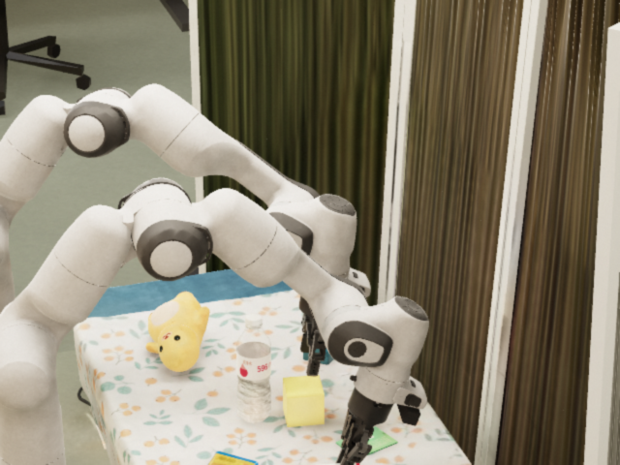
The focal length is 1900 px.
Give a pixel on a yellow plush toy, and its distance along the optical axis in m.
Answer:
(173,325), 3.786 m

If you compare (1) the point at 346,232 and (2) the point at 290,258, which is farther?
(1) the point at 346,232

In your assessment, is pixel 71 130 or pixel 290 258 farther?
pixel 71 130

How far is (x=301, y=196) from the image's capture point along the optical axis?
3.550 m

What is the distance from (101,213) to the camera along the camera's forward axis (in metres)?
3.075

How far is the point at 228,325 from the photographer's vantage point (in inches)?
156.31

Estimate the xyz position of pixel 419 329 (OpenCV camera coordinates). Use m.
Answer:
(0.189, 0.167, 3.267)

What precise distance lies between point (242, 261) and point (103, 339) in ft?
2.890

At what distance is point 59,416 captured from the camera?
10.600 feet

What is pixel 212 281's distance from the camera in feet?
13.617

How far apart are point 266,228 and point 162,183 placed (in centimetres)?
19.2

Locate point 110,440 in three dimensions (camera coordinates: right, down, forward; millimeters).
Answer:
(-386, 403, 3691)

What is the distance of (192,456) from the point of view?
3.524m

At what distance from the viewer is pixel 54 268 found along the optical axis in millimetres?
3091

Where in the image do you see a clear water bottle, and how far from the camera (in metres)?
(253, 350), 3.548 metres

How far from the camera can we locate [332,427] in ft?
11.844

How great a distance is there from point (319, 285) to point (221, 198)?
307mm

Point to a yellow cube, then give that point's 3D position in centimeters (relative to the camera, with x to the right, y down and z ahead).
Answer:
(299, 392), at (-1.9, 30.2, 359.2)

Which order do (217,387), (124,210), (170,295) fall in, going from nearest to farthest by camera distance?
(124,210) → (217,387) → (170,295)

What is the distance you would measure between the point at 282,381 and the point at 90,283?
77.3 cm
